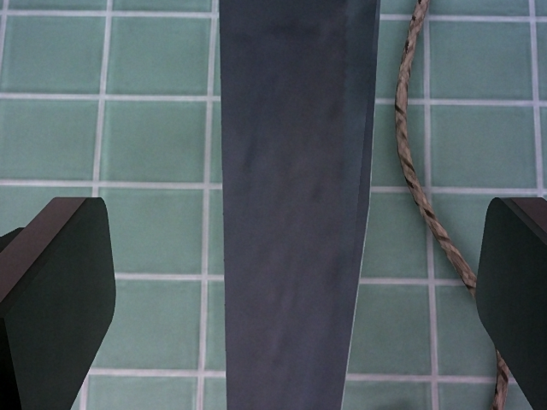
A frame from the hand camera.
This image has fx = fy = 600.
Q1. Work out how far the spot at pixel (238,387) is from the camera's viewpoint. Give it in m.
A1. 0.106m

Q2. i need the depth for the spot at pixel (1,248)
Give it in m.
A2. 0.084m

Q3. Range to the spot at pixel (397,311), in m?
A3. 0.246m

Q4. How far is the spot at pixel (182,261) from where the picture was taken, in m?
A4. 0.249m

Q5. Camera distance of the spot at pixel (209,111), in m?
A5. 0.258m

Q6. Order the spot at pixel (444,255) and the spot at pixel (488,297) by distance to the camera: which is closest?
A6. the spot at pixel (488,297)

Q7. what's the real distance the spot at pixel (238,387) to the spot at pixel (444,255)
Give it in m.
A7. 0.164m

